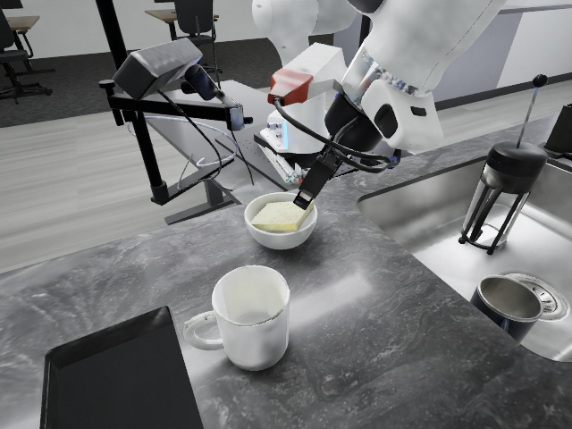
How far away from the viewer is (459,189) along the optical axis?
0.819m

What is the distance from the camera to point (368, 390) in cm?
34.8

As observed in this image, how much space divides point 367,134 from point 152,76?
0.231 m

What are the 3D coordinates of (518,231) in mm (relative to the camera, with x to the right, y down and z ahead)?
(563, 40, 787)

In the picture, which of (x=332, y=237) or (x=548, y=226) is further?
(x=548, y=226)

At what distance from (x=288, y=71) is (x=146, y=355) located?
1.852ft

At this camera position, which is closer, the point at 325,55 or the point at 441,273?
the point at 325,55

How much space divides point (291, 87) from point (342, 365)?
1.002 ft

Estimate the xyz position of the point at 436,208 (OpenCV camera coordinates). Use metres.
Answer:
(0.375, -0.014, 0.812)

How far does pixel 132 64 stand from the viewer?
301 mm

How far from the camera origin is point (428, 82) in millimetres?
314

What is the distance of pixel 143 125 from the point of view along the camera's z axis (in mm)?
697

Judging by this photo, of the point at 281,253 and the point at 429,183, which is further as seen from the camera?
the point at 429,183

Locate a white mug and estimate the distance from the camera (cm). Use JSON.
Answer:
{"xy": [246, 311], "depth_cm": 41.2}

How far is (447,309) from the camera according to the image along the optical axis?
430 mm

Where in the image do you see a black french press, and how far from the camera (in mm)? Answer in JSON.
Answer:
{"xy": [495, 224], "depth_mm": 689}

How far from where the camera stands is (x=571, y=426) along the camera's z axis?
31.8 centimetres

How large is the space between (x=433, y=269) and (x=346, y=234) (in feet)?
0.857

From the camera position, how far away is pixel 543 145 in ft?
2.658
